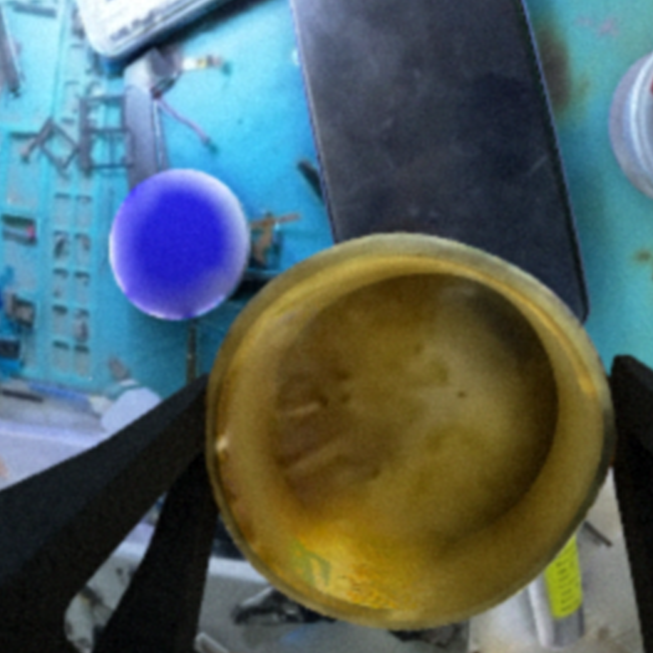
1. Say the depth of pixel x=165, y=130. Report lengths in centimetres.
21.8 centimetres
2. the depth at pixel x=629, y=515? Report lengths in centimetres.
9.9 centimetres
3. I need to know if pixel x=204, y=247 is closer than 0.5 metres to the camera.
Yep
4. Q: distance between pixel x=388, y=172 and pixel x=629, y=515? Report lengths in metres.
0.130 metres
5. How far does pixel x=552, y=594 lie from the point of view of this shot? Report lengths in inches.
8.3 inches
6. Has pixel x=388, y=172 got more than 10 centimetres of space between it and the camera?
Yep
